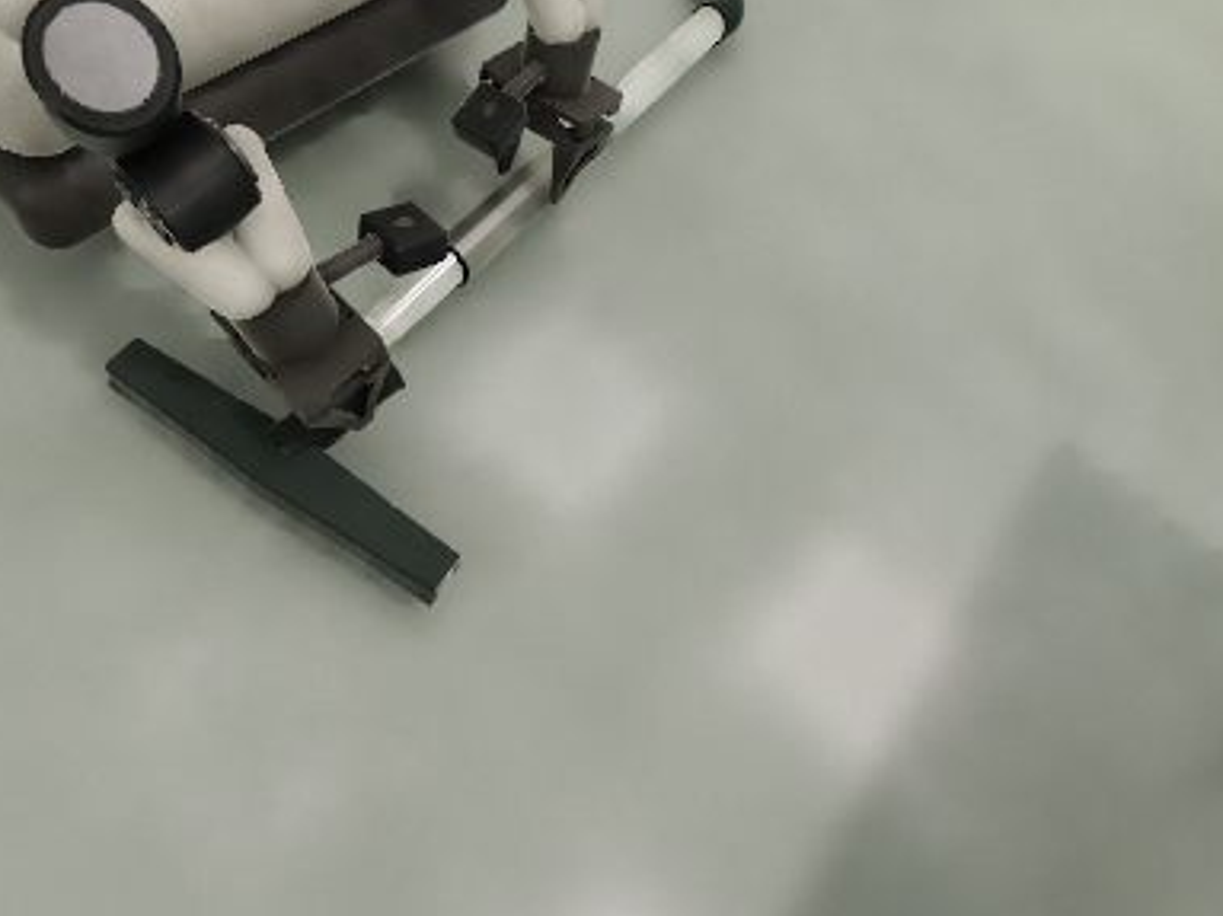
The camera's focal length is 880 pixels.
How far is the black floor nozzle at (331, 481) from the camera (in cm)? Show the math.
True span ≈ 27.5 cm
Endpoints: (122, 347), (459, 563)
Span in the image = √((459 - 122)² + (563 - 347)²) = 400 px
Distance from the camera = focal length × true span / span in the image = 880 × 27.5 / 400 = 60.5 cm
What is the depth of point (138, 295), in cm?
68.5
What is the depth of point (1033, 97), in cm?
102.9
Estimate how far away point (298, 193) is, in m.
0.757
